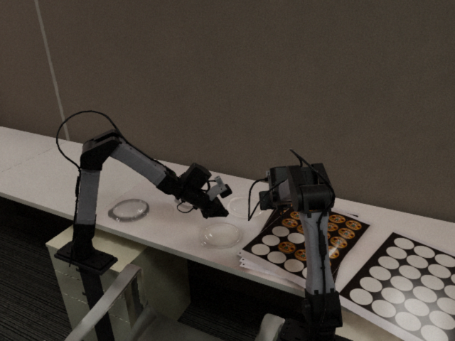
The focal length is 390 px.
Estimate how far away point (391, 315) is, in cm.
107.4
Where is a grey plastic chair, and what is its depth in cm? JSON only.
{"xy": [167, 329], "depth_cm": 140.9}
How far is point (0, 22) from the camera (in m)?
2.092
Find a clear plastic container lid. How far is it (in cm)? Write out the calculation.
Location: (216, 230)
Endpoints: (199, 235), (241, 235)
Span in the image = 241 − 199 = 42 px
Physical span ≈ 15.3 cm
Depth = focal length × physical span ÷ span in the image = 390 × 15.3 ÷ 42 = 142.1 cm
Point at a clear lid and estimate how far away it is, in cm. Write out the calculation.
Location: (125, 207)
Endpoints: (110, 209), (149, 209)
Span in the image = 149 − 110 = 39 px
Physical span ≈ 15.9 cm
Depth = focal length × physical span ÷ span in the image = 390 × 15.9 ÷ 39 = 159.0 cm
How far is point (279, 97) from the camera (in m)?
1.558
